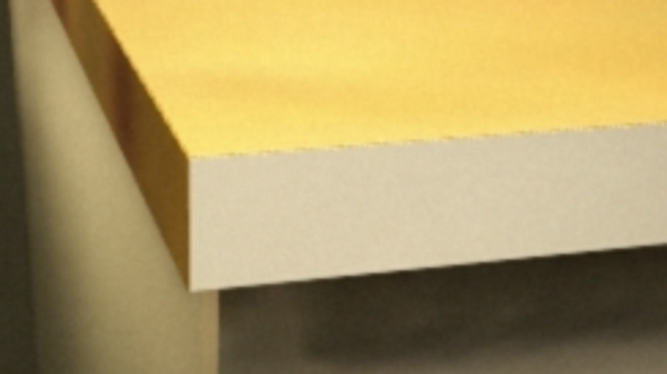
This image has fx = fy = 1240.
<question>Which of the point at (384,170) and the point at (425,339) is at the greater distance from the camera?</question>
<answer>The point at (425,339)</answer>
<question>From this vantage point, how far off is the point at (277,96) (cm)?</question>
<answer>25.8 centimeters</answer>
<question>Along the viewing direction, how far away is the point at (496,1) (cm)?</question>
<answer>34.2 centimeters</answer>
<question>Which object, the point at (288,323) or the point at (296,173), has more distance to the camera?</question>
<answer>The point at (288,323)</answer>
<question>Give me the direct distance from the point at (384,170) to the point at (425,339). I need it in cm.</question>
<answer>5.9 centimeters</answer>
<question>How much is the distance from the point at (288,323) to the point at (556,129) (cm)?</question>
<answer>7.1 centimeters</answer>
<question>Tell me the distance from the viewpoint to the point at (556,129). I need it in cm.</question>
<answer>24.7 centimeters</answer>
